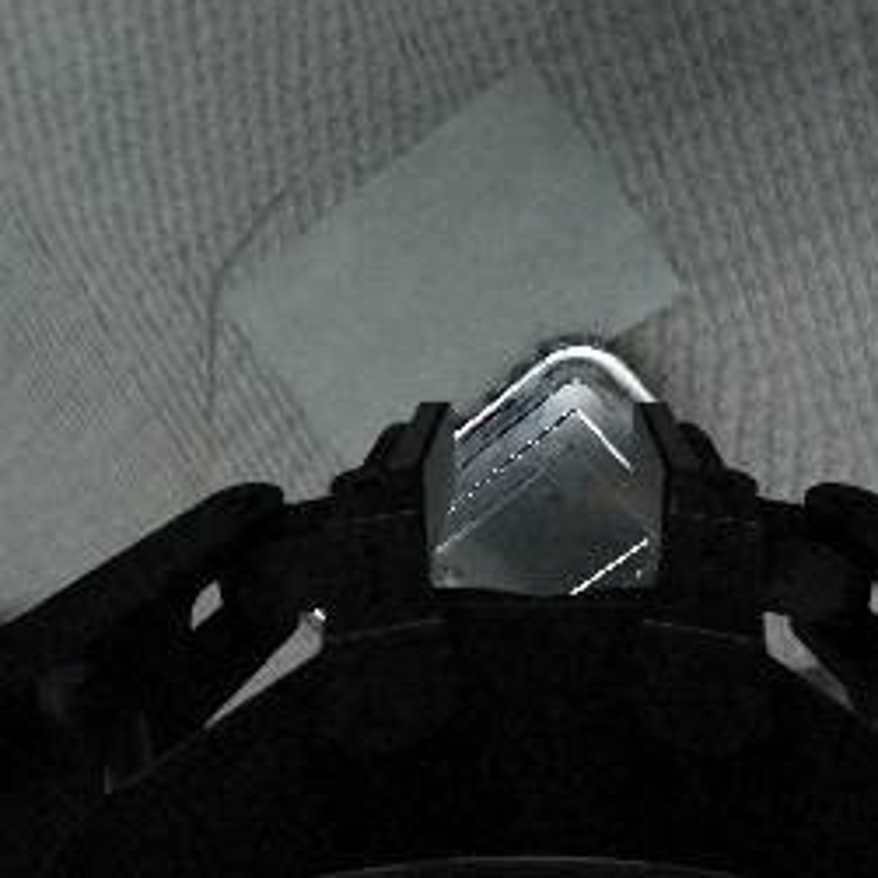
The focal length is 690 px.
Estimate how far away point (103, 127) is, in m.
0.363
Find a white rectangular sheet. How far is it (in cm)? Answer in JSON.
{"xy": [498, 250], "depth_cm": 37.1}
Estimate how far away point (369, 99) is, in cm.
35.1
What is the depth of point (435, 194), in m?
0.363
